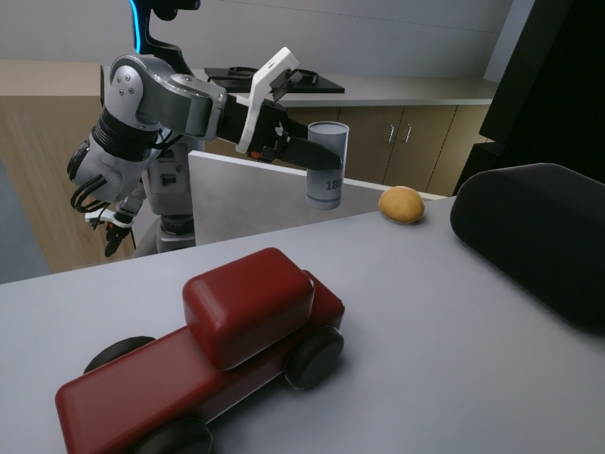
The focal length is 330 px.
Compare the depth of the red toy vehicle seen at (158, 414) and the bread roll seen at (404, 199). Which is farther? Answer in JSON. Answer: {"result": "bread roll"}
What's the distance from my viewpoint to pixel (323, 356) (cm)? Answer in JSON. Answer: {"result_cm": 21.1}
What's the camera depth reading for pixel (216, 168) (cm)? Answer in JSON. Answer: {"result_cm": 55.1}
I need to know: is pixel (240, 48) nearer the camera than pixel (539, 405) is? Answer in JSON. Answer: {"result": false}
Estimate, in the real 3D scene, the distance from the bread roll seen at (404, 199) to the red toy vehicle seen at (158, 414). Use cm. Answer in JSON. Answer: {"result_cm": 33.4}
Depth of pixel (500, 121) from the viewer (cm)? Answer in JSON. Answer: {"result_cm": 56.2}
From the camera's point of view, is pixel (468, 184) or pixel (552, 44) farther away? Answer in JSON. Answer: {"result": "pixel (552, 44)"}
